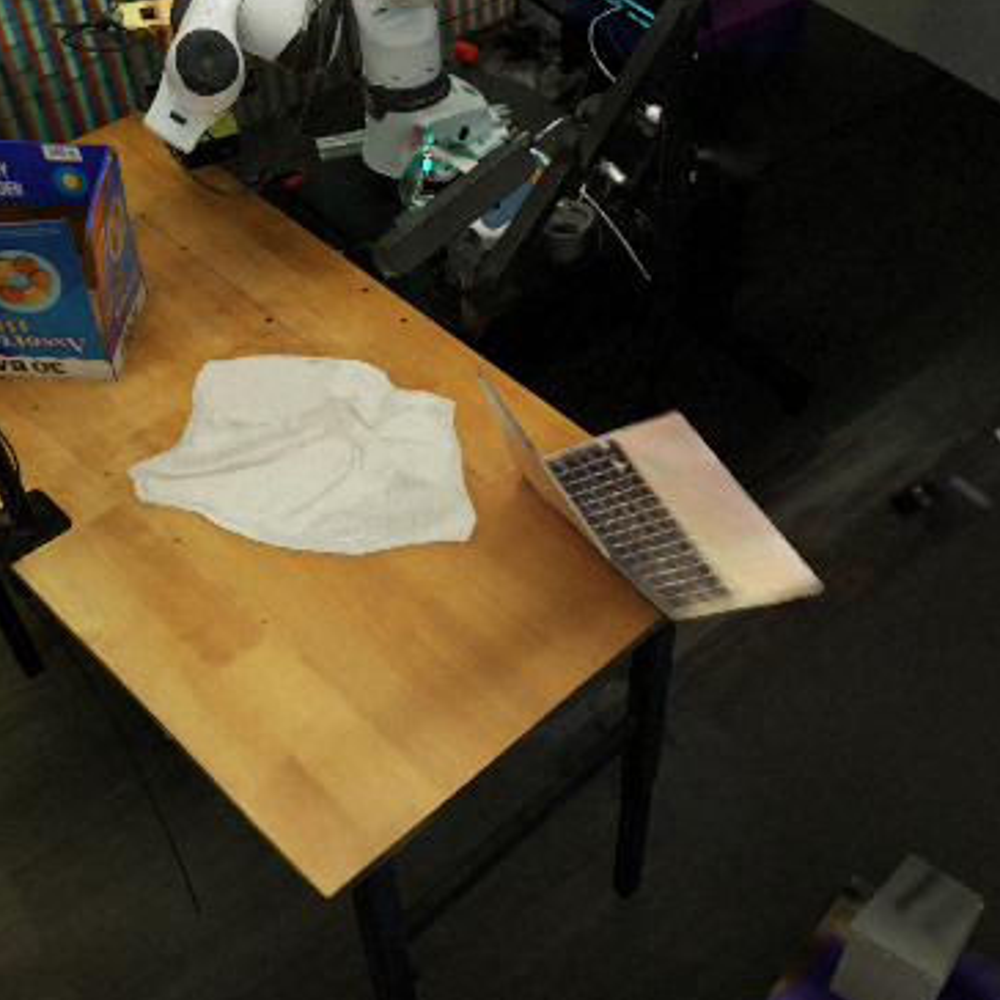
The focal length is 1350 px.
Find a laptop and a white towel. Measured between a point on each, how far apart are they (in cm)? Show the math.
Laptop: at (663, 542), depth ≈ 150.5 cm
White towel: at (364, 432), depth ≈ 161.2 cm
Gap across the image ≈ 37.8 cm
Depth gap = 161.2 - 150.5 = 10.7 cm
Total distance = √(gap across the image² + depth gap²) = √(37.8² + 10.7²) = 39.3 cm
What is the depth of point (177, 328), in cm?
173.0
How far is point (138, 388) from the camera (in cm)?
165.9
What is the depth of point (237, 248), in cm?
183.6
